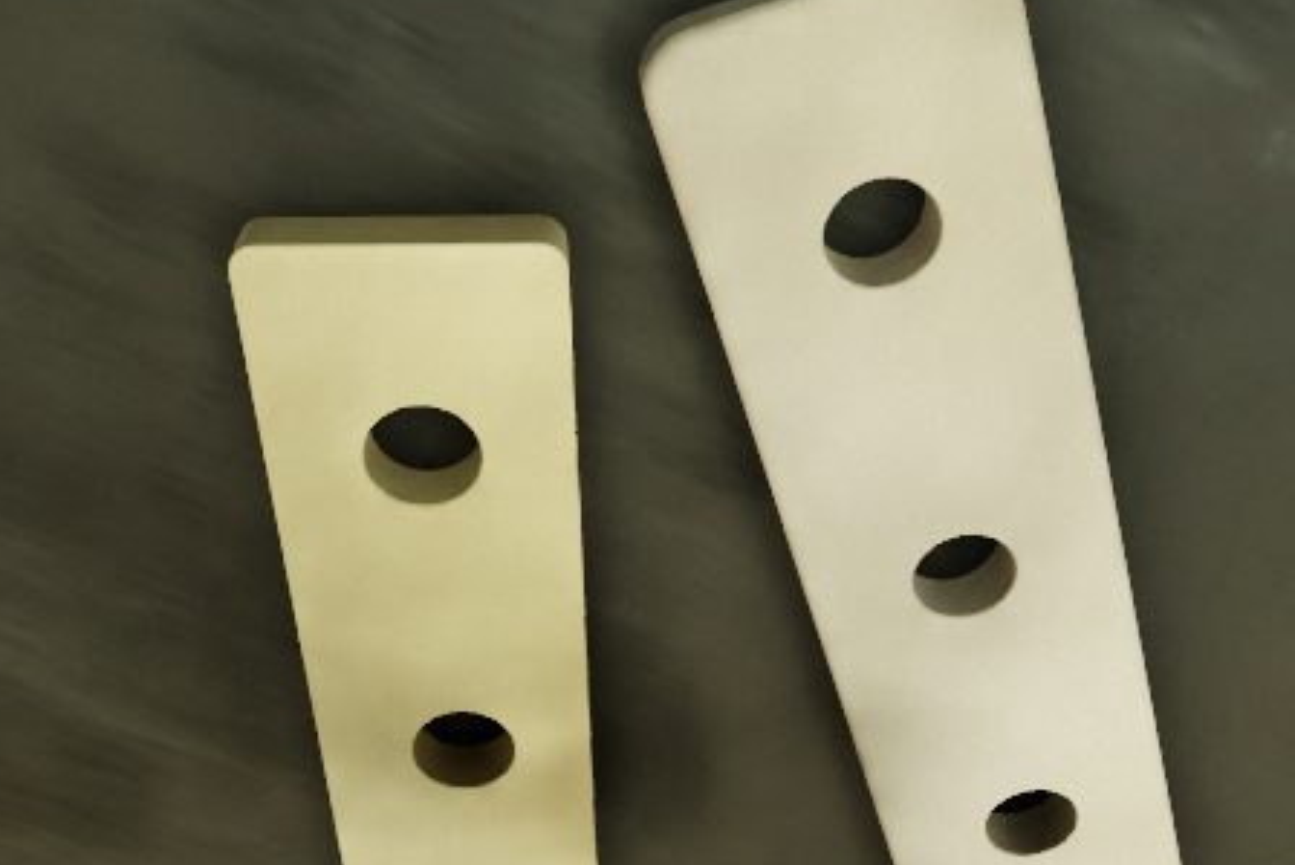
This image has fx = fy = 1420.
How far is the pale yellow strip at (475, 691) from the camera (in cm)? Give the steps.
Actual size: about 2.8 cm
Edge pixels: (312, 700), (589, 686)
Size in the image = sqrt((589 - 312)^2 + (700 - 686)^2) = 277 px
Distance from the camera = focal length * actual size / size in the image = 1420 * 2.8 / 277 = 14.4 cm
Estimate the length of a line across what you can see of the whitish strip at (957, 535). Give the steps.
Actual size: about 3.0 cm
Edge pixels: (798, 567), (1115, 504)
Size in the image = sqrt((1115 - 798)^2 + (567 - 504)^2) = 323 px
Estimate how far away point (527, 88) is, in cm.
11.8
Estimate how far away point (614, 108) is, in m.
0.119
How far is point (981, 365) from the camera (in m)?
0.124
